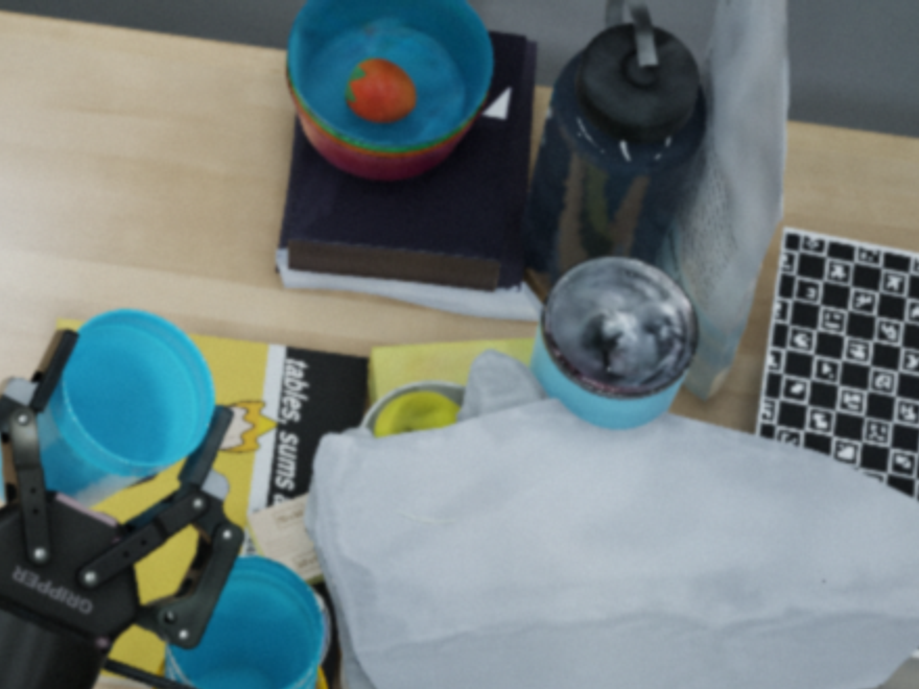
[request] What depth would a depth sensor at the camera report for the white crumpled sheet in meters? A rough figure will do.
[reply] 1.6
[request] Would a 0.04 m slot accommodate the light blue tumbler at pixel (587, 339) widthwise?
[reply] No.
